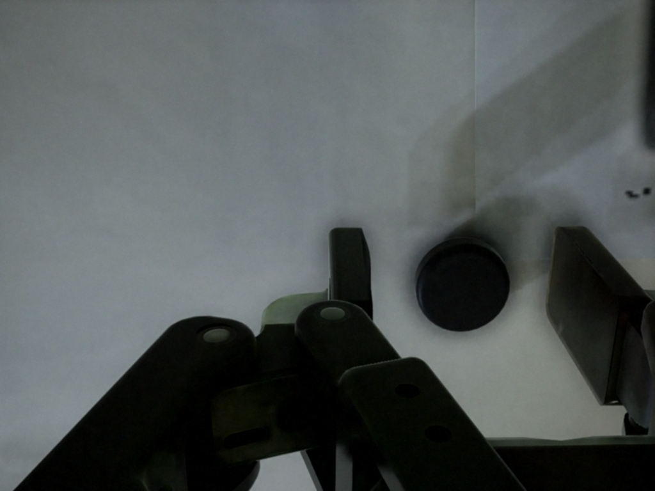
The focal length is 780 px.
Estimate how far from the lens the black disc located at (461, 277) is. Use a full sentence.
The black disc located at (461, 277) is at a depth of 6.8 inches.
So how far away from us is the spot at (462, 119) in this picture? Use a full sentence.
Along the camera's viewing axis, the spot at (462, 119) is 6.6 inches out.
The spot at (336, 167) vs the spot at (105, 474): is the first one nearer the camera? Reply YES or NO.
NO
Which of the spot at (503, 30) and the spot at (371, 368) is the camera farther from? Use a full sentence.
Between the spot at (503, 30) and the spot at (371, 368), the greater distance from the camera belongs to the spot at (503, 30).
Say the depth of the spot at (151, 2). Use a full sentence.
The spot at (151, 2) appears at a camera distance of 6.2 inches.
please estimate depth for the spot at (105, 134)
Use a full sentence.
Looking through the camera, the spot at (105, 134) is about 6.6 inches away.
